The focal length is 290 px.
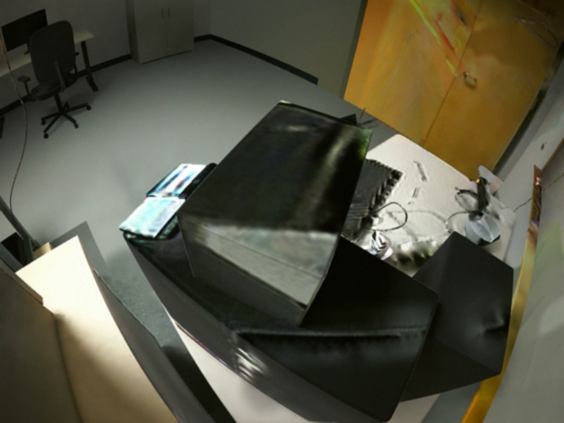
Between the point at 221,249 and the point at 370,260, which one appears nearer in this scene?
the point at 221,249

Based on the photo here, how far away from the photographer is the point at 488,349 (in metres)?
0.31

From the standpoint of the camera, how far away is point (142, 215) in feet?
1.17

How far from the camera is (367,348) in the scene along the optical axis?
10.96 inches

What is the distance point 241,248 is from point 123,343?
43.0 cm

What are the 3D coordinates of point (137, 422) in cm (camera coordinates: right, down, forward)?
(-25.4, 37.2, 36.1)

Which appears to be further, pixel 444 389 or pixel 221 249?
pixel 444 389

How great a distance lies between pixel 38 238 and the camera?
1.48 m

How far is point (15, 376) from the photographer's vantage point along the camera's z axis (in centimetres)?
23.0

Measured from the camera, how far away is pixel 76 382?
37.7cm

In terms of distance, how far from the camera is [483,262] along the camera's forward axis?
16.52 inches

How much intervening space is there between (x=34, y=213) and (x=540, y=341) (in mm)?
2732

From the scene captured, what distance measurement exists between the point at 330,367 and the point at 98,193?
2.10 metres

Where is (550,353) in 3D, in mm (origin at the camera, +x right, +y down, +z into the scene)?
(521, 276, 328)

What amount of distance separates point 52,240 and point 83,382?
1.62 metres

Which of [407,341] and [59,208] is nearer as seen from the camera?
[407,341]

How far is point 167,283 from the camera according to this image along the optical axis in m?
0.33
